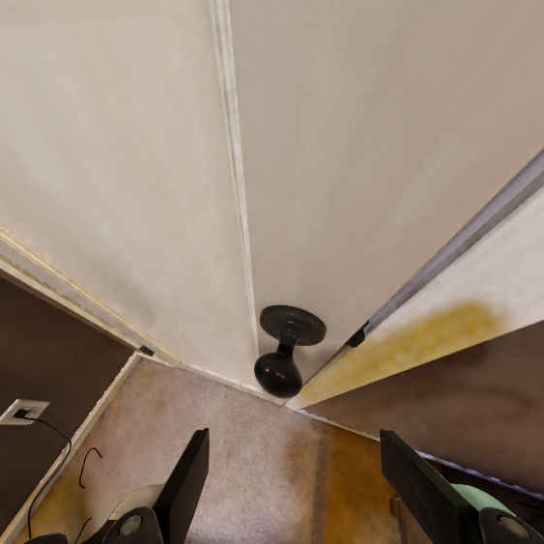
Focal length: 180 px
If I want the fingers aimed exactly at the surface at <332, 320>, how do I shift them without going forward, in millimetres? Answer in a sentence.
Aligning the claw with the surface at <332, 320> in the tool frame takes 46 mm to the right and 59 mm up.
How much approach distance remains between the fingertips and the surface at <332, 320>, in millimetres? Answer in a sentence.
The along-axis distance from the fingertips to the surface at <332, 320> works out to 51 mm.
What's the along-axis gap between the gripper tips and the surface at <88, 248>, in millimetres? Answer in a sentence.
Along the tool axis, the surface at <88, 248> sits beyond the tool tip by 113 mm.
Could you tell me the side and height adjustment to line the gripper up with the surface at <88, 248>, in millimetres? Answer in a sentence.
The gripper is lined up with the surface at <88, 248> once it moves 237 mm to the left and 144 mm up.
